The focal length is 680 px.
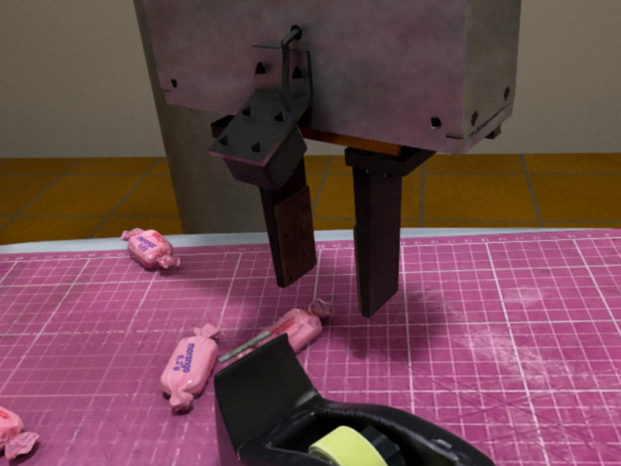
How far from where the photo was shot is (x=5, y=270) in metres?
0.441

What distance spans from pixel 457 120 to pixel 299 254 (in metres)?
0.131

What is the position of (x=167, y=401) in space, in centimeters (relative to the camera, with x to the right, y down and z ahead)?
(-6.7, 7.9, 31.6)

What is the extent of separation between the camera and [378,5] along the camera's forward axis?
223mm

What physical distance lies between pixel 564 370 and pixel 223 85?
0.198 meters

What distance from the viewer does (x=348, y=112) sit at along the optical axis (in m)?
0.250

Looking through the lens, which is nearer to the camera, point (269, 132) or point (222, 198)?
point (269, 132)

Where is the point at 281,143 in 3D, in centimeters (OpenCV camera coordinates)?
(-1.1, -3.3, 24.7)

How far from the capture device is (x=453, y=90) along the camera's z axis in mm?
221

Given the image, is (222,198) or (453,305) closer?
(453,305)

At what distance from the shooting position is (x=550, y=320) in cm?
34.4

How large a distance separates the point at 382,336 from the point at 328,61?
0.506ft

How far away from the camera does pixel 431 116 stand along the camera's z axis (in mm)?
230

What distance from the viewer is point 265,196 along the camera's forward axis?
0.312 meters

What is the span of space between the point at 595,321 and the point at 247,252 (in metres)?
0.206

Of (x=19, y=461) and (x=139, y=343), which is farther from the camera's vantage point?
(x=139, y=343)

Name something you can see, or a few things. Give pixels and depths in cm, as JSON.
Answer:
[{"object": "pink wrapped candy", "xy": [180, 370], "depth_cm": 31.6}]

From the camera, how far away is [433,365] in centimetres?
32.2
